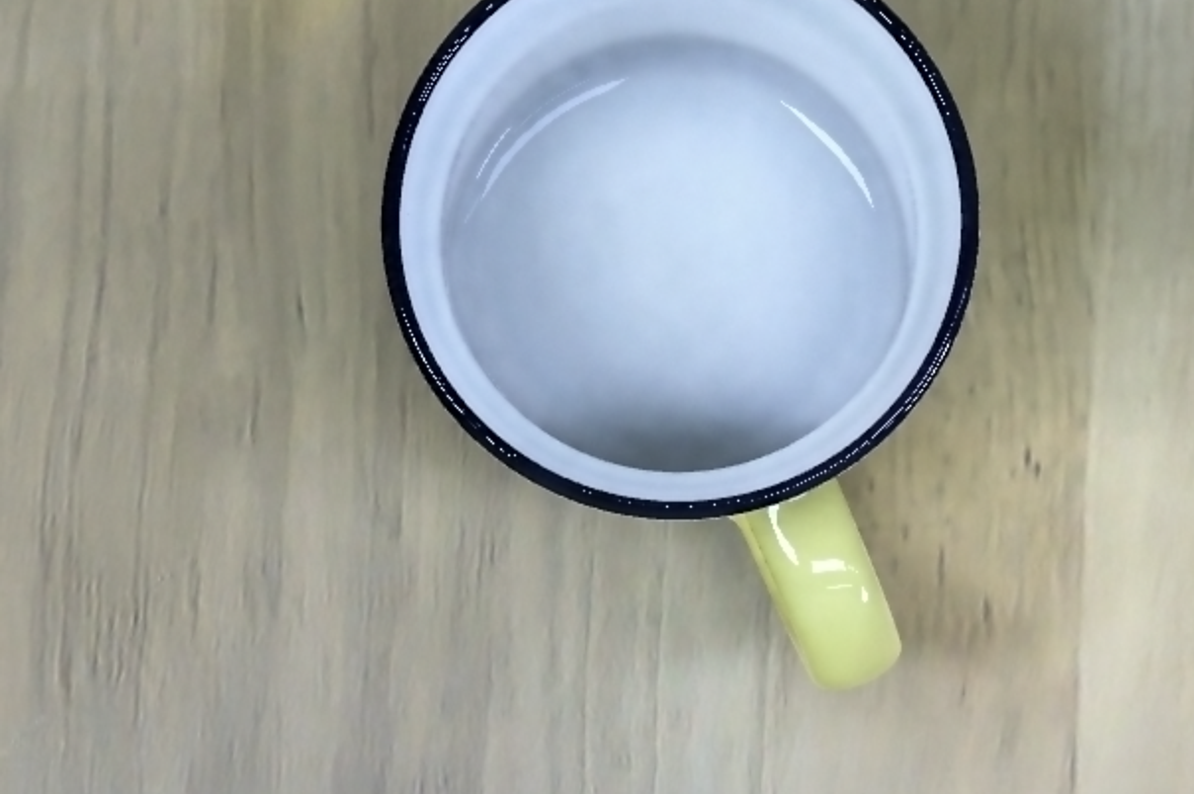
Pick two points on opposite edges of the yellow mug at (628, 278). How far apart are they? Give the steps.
True size ≈ 9.3 cm
Edge pixels: (381, 229), (954, 343)
Apparent size = √((954 − 381)² + (343 − 229)²) = 584 px
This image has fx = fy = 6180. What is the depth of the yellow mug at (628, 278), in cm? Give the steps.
Distance from the camera = focal length × true size ÷ apparent size = 6180 × 9.3 ÷ 584 = 98.4 cm
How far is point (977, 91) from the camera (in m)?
1.081
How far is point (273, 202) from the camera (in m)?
1.071
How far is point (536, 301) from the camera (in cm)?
106.2
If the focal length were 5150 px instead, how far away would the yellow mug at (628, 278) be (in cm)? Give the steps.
Distance from the camera = focal length × true size ÷ apparent size = 5150 × 9.3 ÷ 584 = 82.0 cm
